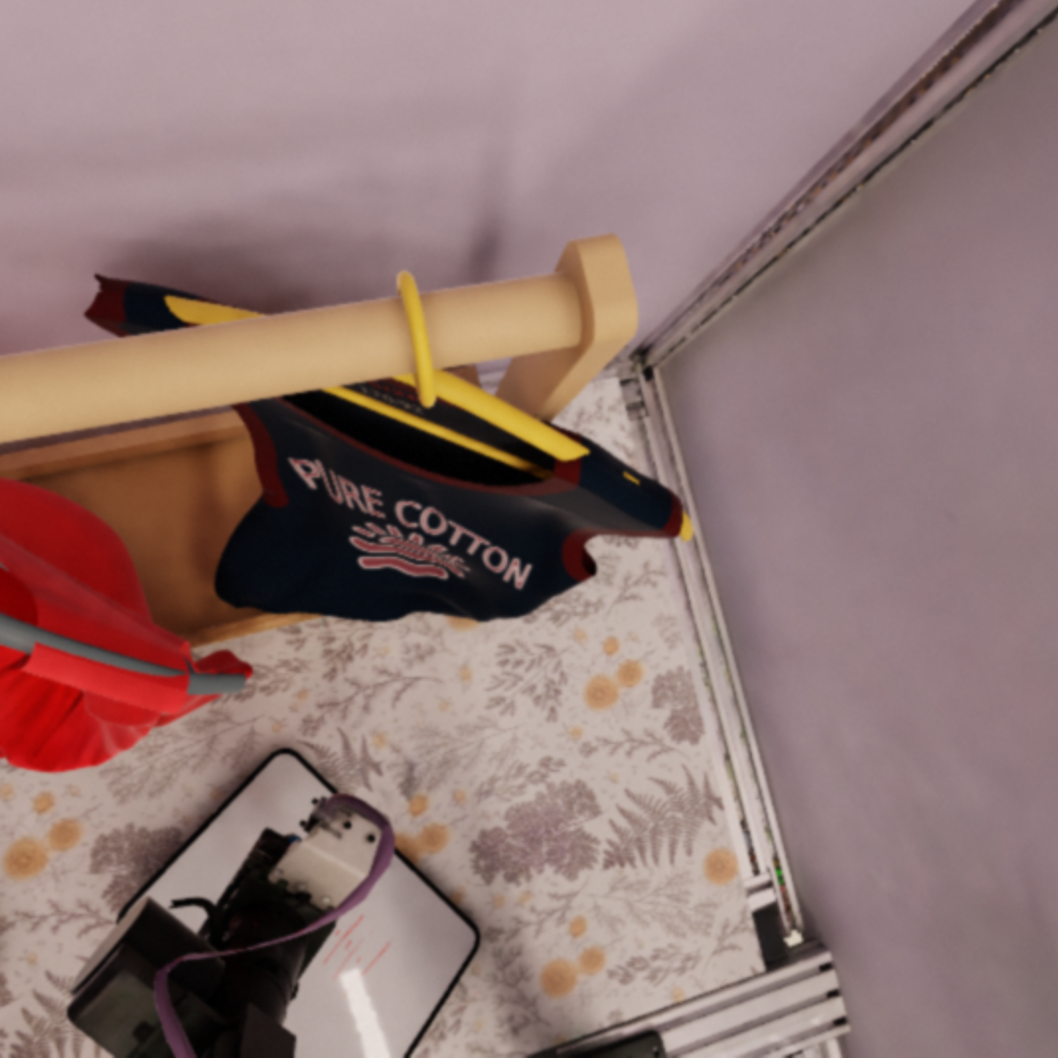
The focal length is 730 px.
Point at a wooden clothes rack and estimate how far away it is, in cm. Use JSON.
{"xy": [316, 352], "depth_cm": 25.4}
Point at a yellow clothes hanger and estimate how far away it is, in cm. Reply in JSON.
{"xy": [549, 441], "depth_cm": 34.9}
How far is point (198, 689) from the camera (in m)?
0.373
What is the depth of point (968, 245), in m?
0.446
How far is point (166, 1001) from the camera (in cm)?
36.0
